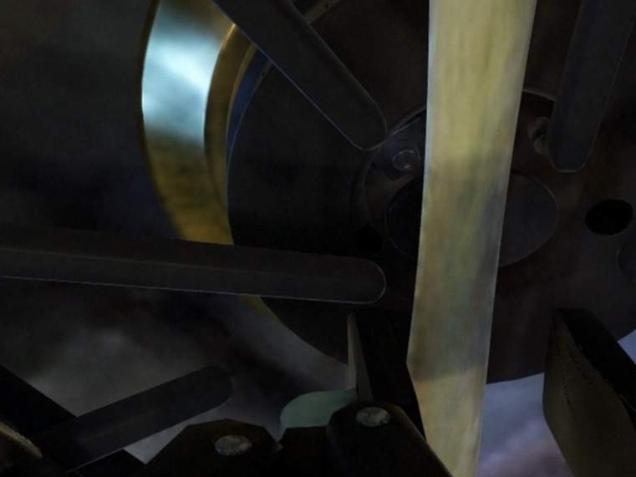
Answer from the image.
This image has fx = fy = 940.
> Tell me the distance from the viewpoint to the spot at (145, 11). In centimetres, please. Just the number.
22.1
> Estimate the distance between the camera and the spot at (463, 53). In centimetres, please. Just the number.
14.5
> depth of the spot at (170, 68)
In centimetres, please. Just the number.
22.5
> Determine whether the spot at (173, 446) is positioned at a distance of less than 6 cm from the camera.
No
